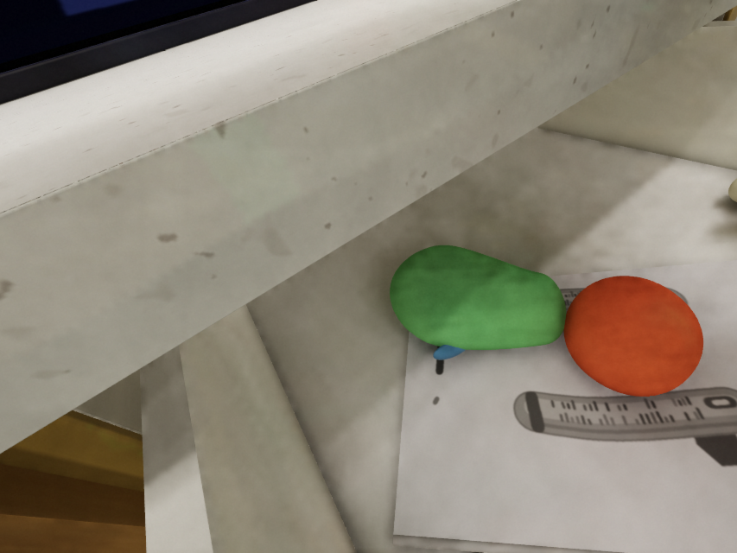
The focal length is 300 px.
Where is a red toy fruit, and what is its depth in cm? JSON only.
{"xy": [609, 327], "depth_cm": 12.9}
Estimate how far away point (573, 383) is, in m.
0.156
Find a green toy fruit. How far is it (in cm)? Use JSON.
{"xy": [435, 305], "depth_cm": 15.2}
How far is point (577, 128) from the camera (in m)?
0.324
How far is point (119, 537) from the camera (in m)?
0.104
